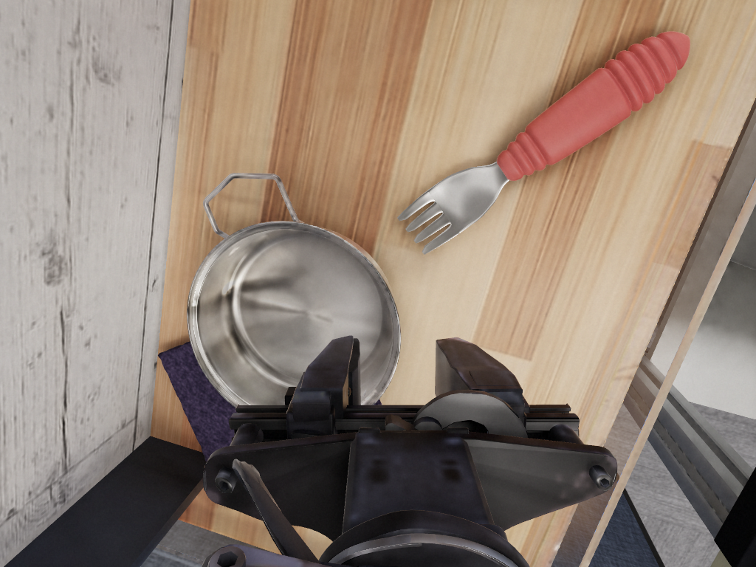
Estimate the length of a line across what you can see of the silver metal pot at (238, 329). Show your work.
Actual size: about 9.6 cm
Edges: (189, 291), (390, 287)
Size in the image = sqrt((390 - 189)^2 + (291 - 287)^2) = 201 px
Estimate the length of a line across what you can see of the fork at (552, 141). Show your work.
Actual size: about 2.1 cm
Edges: (536, 117), (564, 157)
Size in the image = sqrt((564 - 536)^2 + (157 - 117)^2) = 49 px
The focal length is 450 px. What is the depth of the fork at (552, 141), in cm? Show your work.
Distance = focal length * actual size / size in the image = 450 * 2.1 / 49 = 19.3 cm
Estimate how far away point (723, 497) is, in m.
0.33
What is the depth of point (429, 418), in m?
0.12
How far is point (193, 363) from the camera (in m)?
0.26
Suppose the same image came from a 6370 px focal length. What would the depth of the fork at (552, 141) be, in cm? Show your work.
Distance = focal length * actual size / size in the image = 6370 * 2.1 / 49 = 273.0 cm
